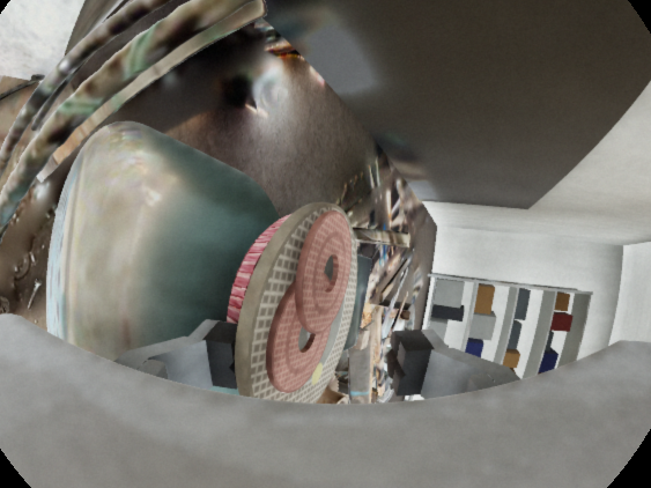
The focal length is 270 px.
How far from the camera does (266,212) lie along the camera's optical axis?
16.3 cm

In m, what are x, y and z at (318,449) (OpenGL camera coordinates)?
(-0.001, -0.027, -0.028)

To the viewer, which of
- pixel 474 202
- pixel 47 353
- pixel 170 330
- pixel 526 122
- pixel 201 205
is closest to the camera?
pixel 47 353

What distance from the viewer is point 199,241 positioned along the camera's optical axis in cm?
10.5

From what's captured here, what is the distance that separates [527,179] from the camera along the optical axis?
0.940 m

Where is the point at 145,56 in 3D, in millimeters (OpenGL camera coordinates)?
(-62, 64, -60)

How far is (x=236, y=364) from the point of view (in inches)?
2.79

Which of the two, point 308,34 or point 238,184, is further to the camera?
point 308,34

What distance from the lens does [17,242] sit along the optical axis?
13.2 cm

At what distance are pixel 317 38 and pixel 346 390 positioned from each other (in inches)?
31.39

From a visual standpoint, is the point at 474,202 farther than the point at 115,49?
Yes

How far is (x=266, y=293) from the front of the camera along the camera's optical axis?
0.075 meters

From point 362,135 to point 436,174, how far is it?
54.7 centimetres

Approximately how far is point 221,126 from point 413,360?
0.391m

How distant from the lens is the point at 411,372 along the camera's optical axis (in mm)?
72

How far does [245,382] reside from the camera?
70 mm
